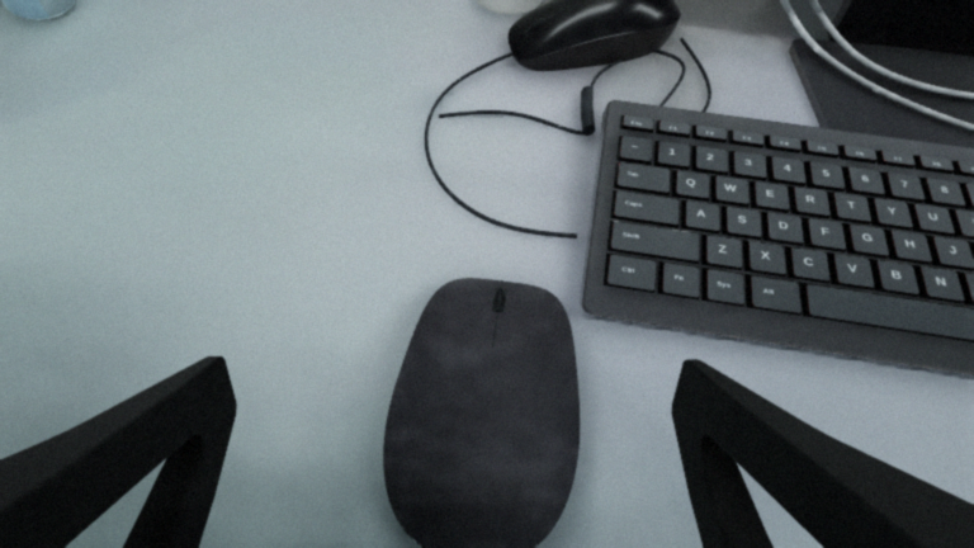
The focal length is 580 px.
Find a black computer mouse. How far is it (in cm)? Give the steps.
Pixel: (561, 39)
Edge pixels: (512, 53), (671, 53)
Apparent size = 671 - 512 = 159 px
Physical size ≈ 10.3 cm
Distance from the camera = focal length × physical size / apparent size = 580 × 10.3 / 159 = 37.6 cm
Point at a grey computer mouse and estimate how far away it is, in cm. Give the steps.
Pixel: (514, 379)
Edge pixels: (388, 412), (579, 412)
Apparent size = 579 - 388 = 191 px
Physical size ≈ 6.4 cm
Distance from the camera = focal length × physical size / apparent size = 580 × 6.4 / 191 = 19.4 cm
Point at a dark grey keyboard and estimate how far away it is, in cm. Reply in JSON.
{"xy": [808, 204], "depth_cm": 27.3}
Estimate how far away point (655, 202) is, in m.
0.27
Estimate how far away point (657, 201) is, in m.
0.27
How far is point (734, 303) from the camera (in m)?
0.24
